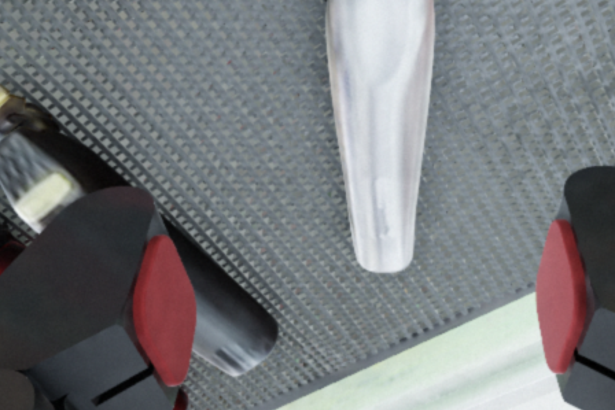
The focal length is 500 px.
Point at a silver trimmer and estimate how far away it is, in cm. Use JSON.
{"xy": [397, 62], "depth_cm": 15.9}
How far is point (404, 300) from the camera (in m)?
0.259
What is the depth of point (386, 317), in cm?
26.4
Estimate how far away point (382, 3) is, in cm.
15.0
